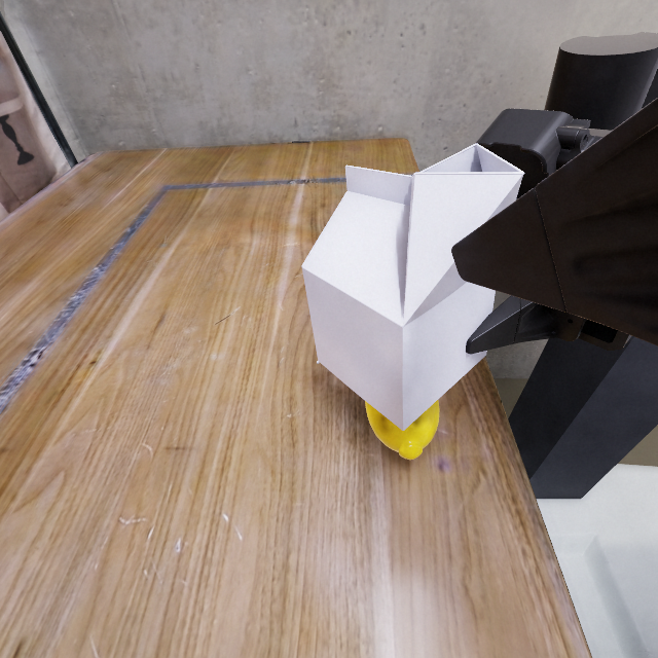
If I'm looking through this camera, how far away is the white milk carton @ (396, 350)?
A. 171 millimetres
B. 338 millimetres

A

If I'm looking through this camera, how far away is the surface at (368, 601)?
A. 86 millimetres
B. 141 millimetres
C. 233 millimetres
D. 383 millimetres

C

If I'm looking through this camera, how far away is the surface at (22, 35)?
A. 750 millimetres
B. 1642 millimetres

A

